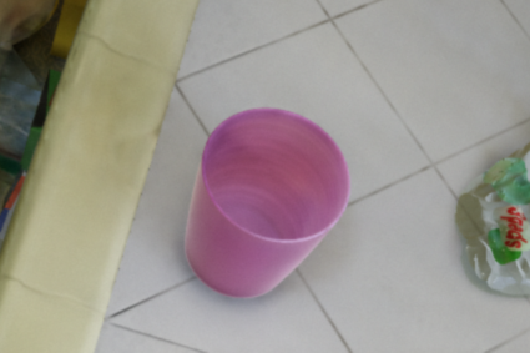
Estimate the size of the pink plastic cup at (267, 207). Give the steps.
Actual span ≈ 10.0 cm
Endpoints: (245, 298), (291, 112)
Span in the image = √((291 − 245)² + (298 − 112)²) = 192 px
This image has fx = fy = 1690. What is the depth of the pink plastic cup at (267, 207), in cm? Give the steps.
Depth = focal length × actual span ÷ span in the image = 1690 × 10.0 ÷ 192 = 88.0 cm
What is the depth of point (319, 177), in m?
0.855
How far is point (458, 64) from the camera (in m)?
0.994
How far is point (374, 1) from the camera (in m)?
1.001
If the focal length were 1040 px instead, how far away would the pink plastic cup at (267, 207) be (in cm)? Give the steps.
Depth = focal length × actual span ÷ span in the image = 1040 × 10.0 ÷ 192 = 54.2 cm
